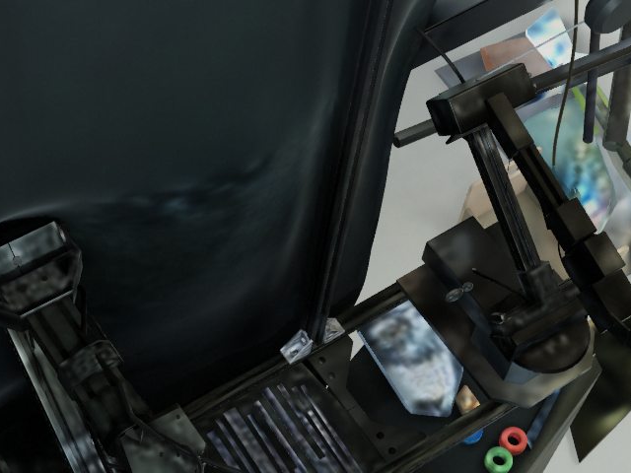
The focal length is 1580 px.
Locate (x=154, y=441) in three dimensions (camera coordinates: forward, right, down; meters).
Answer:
(1.250, -0.127, 0.162)

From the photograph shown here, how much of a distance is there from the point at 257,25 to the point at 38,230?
29.2 centimetres

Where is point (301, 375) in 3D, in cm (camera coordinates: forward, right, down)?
(175.6, -1.6, 15.5)

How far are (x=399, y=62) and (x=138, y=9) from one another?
0.572 metres

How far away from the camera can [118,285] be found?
1.477 m

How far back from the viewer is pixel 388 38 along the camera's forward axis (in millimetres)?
1288

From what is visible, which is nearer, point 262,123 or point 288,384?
point 262,123

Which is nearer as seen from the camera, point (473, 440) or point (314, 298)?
point (314, 298)

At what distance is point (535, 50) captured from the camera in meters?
2.925

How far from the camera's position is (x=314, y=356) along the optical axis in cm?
176.7

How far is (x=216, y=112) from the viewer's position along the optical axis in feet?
4.131

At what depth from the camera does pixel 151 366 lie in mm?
1706

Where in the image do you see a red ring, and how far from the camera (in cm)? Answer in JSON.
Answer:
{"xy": [522, 445], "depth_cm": 190.2}

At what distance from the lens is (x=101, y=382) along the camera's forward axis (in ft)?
4.215

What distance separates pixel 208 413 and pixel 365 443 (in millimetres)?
173

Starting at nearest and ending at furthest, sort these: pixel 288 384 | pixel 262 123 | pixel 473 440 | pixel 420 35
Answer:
pixel 262 123 → pixel 420 35 → pixel 288 384 → pixel 473 440

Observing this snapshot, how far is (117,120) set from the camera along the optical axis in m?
1.201

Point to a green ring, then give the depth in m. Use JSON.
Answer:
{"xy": [501, 469], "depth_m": 1.885}

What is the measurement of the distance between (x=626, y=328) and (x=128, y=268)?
47.5cm
